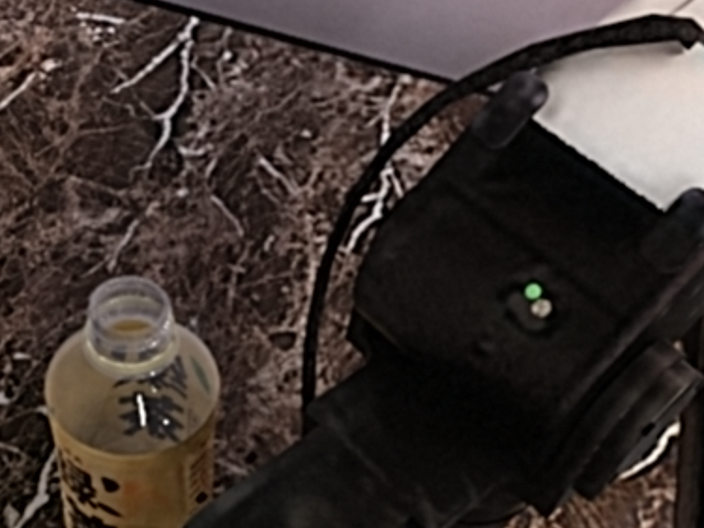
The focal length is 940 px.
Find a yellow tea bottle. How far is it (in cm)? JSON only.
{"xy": [156, 461], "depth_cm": 32.8}
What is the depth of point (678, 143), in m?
0.216
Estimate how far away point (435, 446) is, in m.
0.257
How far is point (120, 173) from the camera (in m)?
0.646
